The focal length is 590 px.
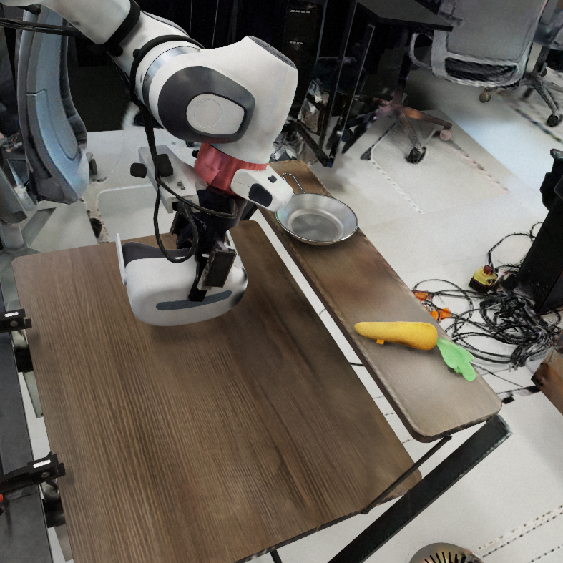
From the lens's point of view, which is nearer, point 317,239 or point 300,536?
point 300,536

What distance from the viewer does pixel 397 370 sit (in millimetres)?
773

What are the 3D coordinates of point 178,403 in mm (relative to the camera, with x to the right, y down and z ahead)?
(-146, 176, 855)

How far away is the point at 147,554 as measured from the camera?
2.277 feet

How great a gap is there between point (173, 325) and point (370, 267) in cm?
31.6

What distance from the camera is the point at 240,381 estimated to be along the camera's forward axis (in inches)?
35.26

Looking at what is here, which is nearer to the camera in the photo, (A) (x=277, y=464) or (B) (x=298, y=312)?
(A) (x=277, y=464)

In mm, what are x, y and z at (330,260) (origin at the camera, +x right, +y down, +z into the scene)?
(78, -33, 931)

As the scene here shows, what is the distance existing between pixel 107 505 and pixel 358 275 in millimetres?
473

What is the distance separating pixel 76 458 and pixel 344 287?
434 millimetres

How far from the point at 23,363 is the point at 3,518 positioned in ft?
0.943

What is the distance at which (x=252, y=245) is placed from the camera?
1.141 m

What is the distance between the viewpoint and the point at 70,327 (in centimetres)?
94.1

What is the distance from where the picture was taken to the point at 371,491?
2.558 ft

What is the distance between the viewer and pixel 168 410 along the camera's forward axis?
0.845m

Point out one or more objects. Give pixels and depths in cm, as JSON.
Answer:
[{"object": "silver pan", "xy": [315, 212], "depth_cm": 102.1}, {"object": "plush toy", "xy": [418, 340], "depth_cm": 77.9}]

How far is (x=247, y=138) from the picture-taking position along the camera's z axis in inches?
28.56

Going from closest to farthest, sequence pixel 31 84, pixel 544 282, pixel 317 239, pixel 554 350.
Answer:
1. pixel 317 239
2. pixel 31 84
3. pixel 554 350
4. pixel 544 282
